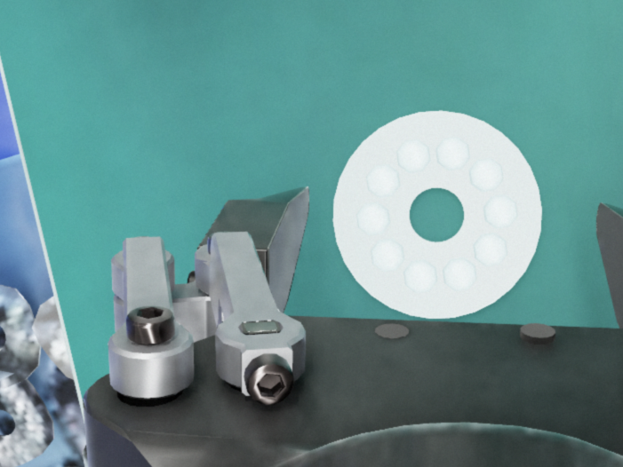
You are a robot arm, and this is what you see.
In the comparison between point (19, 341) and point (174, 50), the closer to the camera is point (174, 50).
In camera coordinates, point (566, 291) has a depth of 284 millimetres.
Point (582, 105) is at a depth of 281 millimetres.
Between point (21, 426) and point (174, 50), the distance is 366 millimetres.
